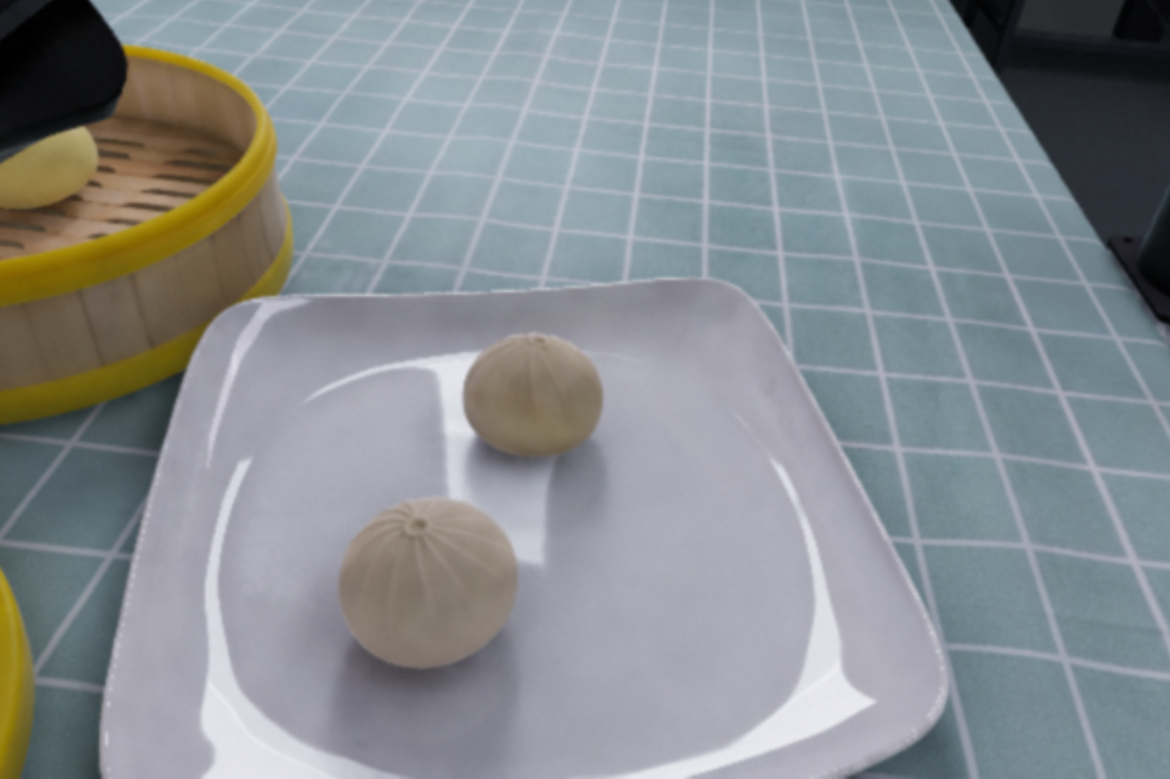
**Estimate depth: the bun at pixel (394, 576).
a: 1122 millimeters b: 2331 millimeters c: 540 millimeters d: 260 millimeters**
d

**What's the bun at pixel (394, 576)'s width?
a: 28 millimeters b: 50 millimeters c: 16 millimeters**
b

